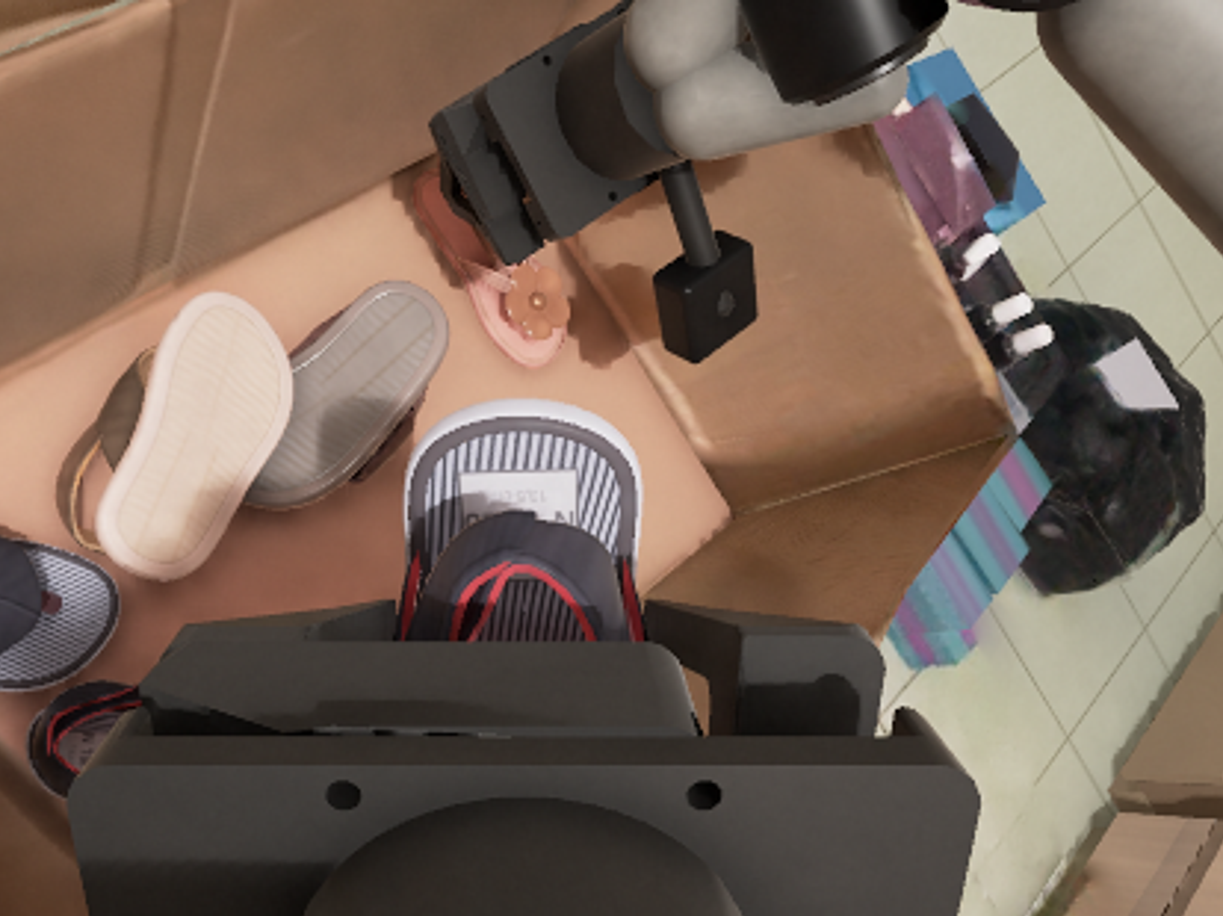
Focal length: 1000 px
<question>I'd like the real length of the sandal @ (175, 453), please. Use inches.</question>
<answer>5.1 in</answer>
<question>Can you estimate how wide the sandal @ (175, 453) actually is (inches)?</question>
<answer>2.9 in</answer>
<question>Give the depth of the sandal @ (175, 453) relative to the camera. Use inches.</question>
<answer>17.0 in</answer>
